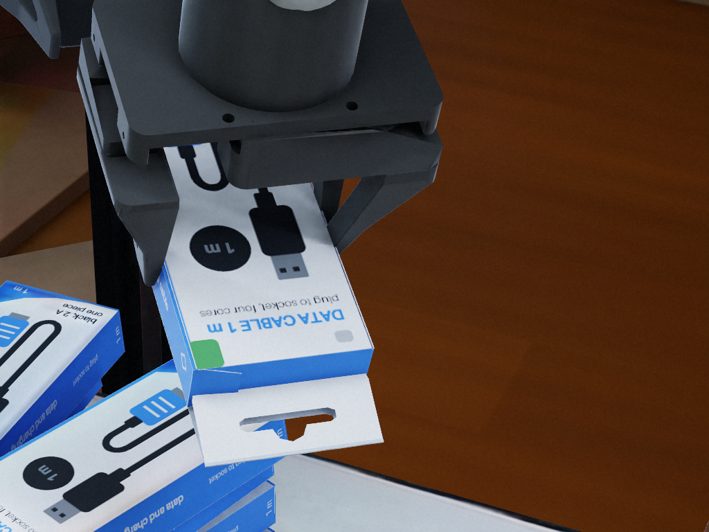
In the comparison between the spot at pixel (113,420) and the spot at pixel (312,87), the closer to the camera is the spot at pixel (312,87).
Measured from the camera, the spot at pixel (194,257) is 68.5 centimeters away.
Straight-line distance, the spot at pixel (312,87) to the spot at pixel (230,320): 9.5 centimeters.
The z-distance from the camera to the spot at pixel (230,320) is 66.9 centimeters.
